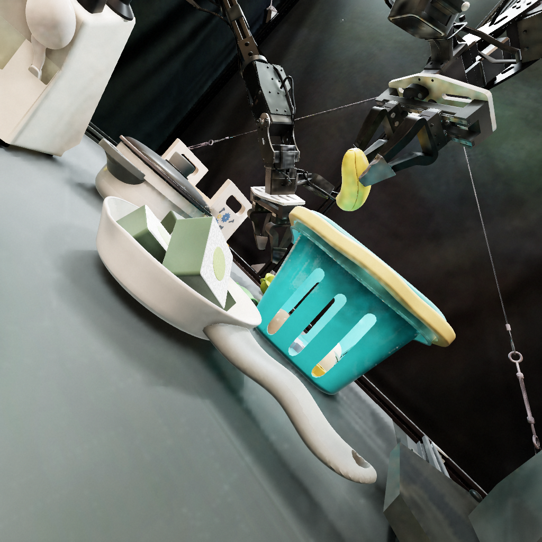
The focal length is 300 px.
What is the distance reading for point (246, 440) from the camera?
0.131 meters

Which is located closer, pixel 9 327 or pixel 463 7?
pixel 9 327

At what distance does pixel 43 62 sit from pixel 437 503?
33.1cm

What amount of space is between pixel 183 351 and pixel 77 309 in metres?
0.056

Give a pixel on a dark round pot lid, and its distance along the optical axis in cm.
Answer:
(177, 168), 32.4 cm

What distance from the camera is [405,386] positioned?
53.2cm

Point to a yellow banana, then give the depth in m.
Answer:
(357, 191), 0.346 m

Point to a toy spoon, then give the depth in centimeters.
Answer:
(54, 27), 17.8 centimeters

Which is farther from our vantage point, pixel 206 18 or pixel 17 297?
pixel 206 18

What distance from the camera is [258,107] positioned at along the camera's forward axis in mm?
472

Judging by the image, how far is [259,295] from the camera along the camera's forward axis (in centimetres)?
56.6

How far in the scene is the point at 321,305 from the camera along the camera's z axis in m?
0.284

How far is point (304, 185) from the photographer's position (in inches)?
21.69

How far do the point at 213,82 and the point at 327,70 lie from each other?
37.7 centimetres

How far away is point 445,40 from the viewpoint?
28.3cm

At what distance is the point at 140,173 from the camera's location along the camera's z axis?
0.906 feet

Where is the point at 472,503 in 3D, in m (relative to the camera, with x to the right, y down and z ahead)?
(0.124, 0.142, 0.182)

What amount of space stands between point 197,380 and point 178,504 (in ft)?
0.207

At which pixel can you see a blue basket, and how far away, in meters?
(361, 314), 0.274 meters

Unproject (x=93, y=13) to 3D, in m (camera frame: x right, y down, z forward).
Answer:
(-0.114, -0.165, 0.191)

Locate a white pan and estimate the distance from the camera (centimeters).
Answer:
(210, 324), 15.2 centimeters

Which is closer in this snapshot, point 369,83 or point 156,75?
point 369,83
